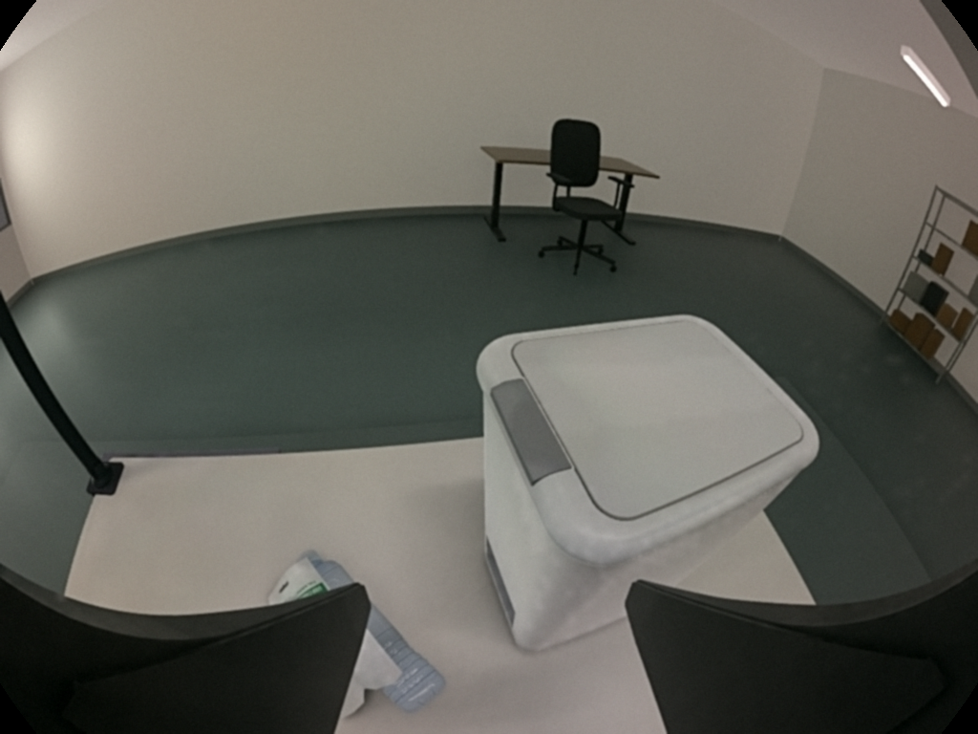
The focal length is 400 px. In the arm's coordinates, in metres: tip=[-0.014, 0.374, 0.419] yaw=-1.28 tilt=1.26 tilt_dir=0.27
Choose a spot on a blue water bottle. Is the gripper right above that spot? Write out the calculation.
Blue water bottle: at (408, 686)
Spot straight below the gripper: (468, 694)
Offset right in the picture ≈ -0.063 m
Offset up in the picture ≈ 0.001 m
Picture right, in the arm's axes = (cos(yaw), sin(yaw)) = (cos(-1.28), sin(-1.28)) = (0.287, -0.958)
Picture up, in the arm's axes = (-sin(yaw), cos(yaw)) = (0.958, 0.287)
Move = offset right * picture right + offset up * picture up = -0.063 * (0.287, -0.958) + 0.001 * (0.958, 0.287) = (-0.017, 0.061) m
Goal = tip + move = (-0.014, 0.374) + (-0.017, 0.061) = (-0.031, 0.435) m
Length of the move = sqrt((-0.017)^2 + 0.061^2) = 0.063 m
Lined up (within 0.02 m)? 0.063 >= 0.02, so no
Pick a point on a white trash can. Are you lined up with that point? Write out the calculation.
White trash can: at (715, 420)
Spot straight below the gripper: (468, 694)
Offset right in the picture ≈ 0.154 m
Offset up in the picture ≈ 0.128 m
Picture right, in the arm's axes = (cos(yaw), sin(yaw)) = (cos(-1.28), sin(-1.28)) = (0.287, -0.958)
Picture up, in the arm's axes = (-sin(yaw), cos(yaw)) = (0.958, 0.287)
Move = offset right * picture right + offset up * picture up = 0.154 * (0.287, -0.958) + 0.128 * (0.958, 0.287) = (0.167, -0.111) m
Goal = tip + move = (-0.014, 0.374) + (0.167, -0.111) = (0.153, 0.263) m
Length of the move = sqrt(0.167^2 + (-0.111)^2) = 0.201 m
Lined up (within 0.02 m)? 0.201 >= 0.02, so no
